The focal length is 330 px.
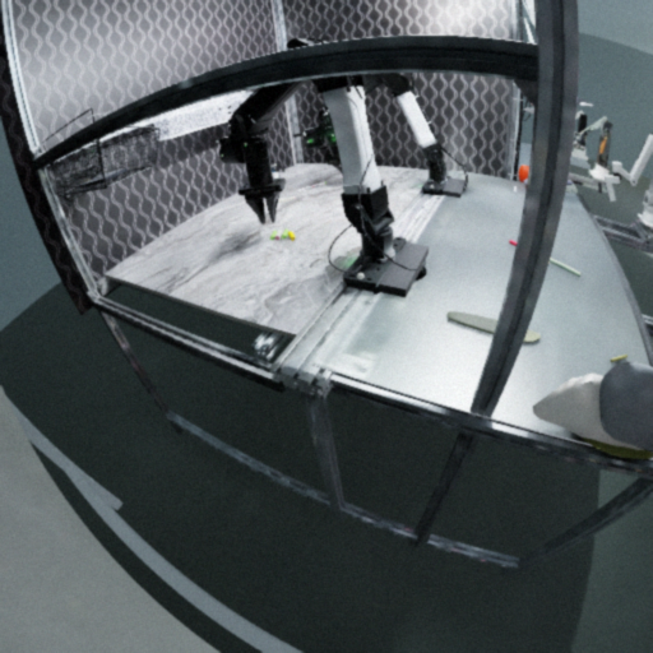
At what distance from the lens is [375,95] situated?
1.190 meters

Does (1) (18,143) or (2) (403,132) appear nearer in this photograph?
(1) (18,143)

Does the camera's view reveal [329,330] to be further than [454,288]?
No

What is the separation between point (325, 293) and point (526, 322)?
0.400 meters

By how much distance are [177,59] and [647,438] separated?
1.522 metres

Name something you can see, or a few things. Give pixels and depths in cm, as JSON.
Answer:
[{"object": "pale green bar", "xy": [459, 319], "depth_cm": 51.1}]

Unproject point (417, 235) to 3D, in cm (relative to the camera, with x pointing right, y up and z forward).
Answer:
(22.2, 22.2, 77.2)

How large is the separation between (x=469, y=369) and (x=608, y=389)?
0.680ft

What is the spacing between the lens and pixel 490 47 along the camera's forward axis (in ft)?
0.520

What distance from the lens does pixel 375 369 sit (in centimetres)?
46.3

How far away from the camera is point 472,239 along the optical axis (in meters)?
0.740

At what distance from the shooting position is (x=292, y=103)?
1378 mm

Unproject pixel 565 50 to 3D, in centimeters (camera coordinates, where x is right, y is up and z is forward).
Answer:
(16.1, 18.6, 12.8)

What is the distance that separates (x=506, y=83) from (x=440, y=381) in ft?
4.021

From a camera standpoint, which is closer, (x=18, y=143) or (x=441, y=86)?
(x=18, y=143)

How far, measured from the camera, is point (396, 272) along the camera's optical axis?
61.7 cm

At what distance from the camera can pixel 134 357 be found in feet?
3.313

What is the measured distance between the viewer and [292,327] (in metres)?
0.561
